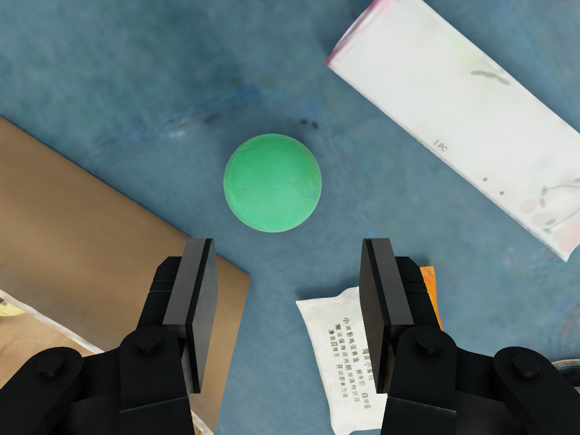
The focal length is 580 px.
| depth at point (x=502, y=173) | 34.4 cm |
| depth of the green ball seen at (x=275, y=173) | 34.2 cm |
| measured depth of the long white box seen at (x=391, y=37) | 32.2 cm |
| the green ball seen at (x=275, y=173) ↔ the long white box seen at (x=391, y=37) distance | 10.0 cm |
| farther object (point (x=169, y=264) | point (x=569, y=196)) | point (x=569, y=196) |
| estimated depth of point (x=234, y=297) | 39.6 cm |
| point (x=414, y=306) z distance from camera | 13.9 cm |
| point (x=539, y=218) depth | 35.3 cm |
